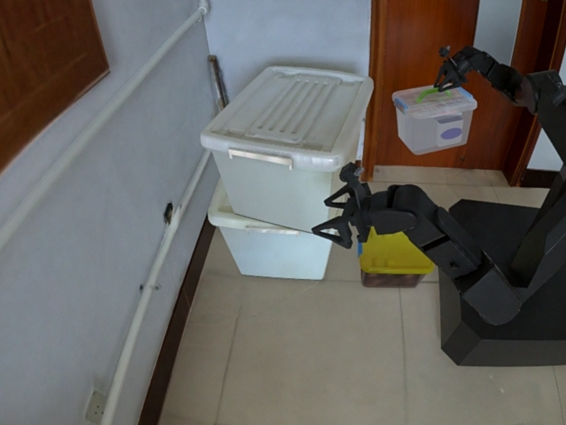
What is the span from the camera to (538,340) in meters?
0.84

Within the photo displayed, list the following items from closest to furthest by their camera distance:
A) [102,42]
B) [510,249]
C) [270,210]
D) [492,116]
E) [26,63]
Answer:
[26,63]
[102,42]
[270,210]
[510,249]
[492,116]

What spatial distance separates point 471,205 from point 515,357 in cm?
60.2

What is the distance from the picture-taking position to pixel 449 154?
5.675ft

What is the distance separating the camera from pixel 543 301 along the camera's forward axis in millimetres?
932

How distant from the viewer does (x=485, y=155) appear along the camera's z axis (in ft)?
5.57

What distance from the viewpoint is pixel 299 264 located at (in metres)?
1.28

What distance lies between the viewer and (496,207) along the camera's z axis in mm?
1244

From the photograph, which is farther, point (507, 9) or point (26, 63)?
point (507, 9)

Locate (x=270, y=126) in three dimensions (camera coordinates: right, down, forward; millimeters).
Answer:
(-31, -223, 899)

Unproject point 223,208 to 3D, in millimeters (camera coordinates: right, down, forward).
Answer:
(-194, -12, 1156)

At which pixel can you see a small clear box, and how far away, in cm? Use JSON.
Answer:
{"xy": [423, 142], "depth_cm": 110.4}

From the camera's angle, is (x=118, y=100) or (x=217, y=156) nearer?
(x=118, y=100)

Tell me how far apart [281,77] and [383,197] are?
728 mm

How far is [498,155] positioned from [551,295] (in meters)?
0.99

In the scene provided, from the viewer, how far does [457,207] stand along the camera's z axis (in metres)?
1.26

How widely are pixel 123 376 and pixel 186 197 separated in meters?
0.62

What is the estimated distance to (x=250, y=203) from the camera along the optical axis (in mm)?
1029

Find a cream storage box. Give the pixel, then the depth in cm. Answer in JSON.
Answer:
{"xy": [273, 259], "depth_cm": 127.3}
